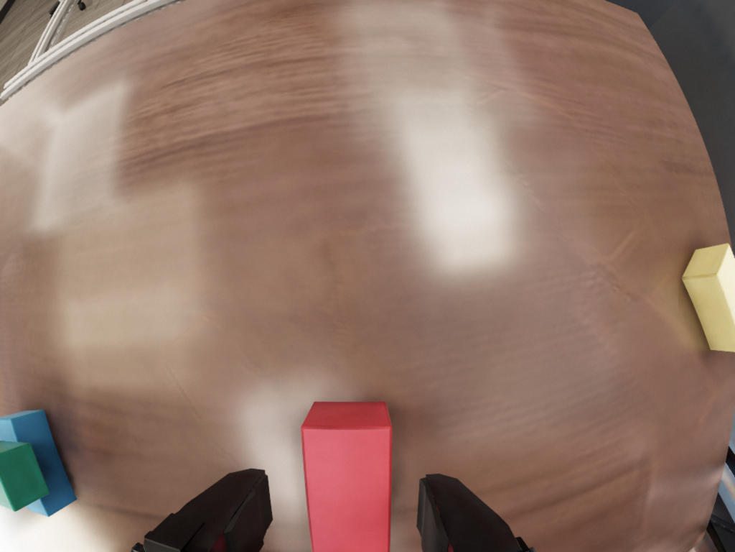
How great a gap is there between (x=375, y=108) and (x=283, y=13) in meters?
0.09

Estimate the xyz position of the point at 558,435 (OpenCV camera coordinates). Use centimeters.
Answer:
(8.8, 7.4, 12.4)

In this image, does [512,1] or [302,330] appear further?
[512,1]

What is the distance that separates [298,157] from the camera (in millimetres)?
134

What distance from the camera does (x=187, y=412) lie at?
4.85 inches

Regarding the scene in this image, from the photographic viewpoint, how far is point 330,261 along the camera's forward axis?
130mm

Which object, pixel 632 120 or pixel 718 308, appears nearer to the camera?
pixel 718 308

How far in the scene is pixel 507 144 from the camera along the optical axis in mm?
137

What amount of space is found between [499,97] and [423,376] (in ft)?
0.45

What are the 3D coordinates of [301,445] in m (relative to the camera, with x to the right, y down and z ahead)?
(-0.027, 0.070, 0.123)

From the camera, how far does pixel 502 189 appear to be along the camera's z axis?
0.13m

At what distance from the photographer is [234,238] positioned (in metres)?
0.13

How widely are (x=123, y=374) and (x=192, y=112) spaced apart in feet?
0.44

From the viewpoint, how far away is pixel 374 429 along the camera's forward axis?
0.314 ft

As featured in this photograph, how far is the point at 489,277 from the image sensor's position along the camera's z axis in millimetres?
131

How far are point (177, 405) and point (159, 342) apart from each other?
29mm
